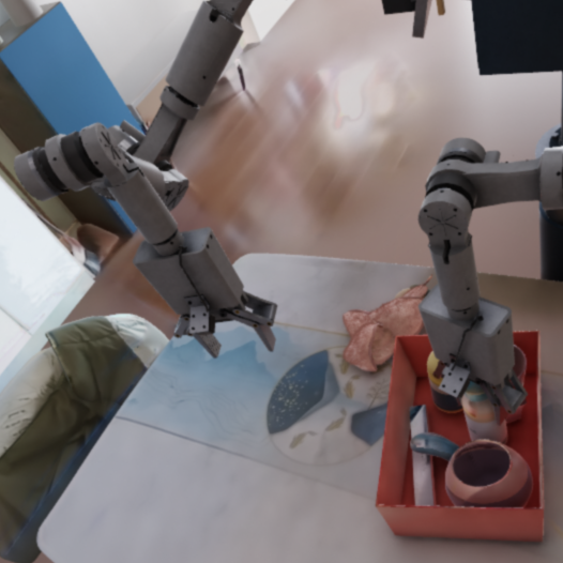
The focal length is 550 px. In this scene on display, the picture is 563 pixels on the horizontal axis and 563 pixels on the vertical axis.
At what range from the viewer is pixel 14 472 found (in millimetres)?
1152

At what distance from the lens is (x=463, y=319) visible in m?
0.570

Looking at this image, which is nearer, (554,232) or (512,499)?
(512,499)

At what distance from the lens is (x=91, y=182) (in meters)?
0.633

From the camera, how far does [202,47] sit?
0.813 meters

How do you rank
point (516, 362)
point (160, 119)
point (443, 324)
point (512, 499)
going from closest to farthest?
point (443, 324), point (512, 499), point (516, 362), point (160, 119)

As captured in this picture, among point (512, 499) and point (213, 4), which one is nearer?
point (512, 499)

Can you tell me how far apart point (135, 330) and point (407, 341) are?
749mm

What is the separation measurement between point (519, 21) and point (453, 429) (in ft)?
1.807

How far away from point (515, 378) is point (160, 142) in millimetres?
593

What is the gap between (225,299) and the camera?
712mm

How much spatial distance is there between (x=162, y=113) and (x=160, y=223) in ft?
0.889

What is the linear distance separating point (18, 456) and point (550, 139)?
1.160m

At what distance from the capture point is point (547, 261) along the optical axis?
3.228 ft

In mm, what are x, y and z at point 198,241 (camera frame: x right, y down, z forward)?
(-92, -38, 677)

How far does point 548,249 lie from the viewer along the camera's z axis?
96.2cm

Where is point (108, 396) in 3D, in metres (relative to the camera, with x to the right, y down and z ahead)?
(-0.390, 0.276, 1.301)

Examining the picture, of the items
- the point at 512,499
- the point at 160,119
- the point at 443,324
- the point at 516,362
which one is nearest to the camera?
the point at 443,324

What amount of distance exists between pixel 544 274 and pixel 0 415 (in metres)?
1.119

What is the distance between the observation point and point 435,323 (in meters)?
0.603

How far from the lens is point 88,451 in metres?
1.263

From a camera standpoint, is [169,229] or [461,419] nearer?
[169,229]

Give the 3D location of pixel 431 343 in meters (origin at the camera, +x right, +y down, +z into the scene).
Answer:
(0.181, 0.076, 0.642)
